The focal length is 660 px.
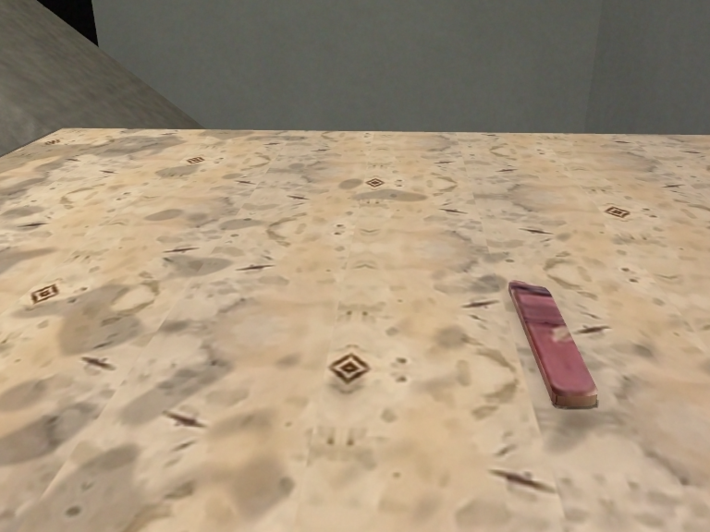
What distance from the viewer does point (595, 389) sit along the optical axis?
0.223 metres

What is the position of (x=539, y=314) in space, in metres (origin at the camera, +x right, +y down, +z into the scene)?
(0.075, 0.020, 0.270)

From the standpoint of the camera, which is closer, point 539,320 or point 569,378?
point 569,378

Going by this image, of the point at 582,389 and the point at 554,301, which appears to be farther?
the point at 554,301

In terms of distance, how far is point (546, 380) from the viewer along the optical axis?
0.230 meters

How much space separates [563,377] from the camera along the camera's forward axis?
0.229 meters

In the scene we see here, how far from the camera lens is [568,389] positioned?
22.3 cm

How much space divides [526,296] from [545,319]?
0.021m

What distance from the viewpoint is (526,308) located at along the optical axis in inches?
10.83

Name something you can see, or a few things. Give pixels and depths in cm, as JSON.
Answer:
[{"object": "red flat bar", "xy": [566, 377], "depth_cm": 22.9}]

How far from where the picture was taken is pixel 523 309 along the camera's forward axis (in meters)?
0.274

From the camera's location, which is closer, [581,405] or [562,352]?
[581,405]

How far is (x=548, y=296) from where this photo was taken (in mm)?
284

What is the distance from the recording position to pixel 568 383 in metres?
0.225

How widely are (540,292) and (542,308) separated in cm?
1.6

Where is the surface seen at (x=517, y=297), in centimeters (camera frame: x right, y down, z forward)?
(6.9, 1.4, 28.4)

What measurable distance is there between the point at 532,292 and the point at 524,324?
27 mm
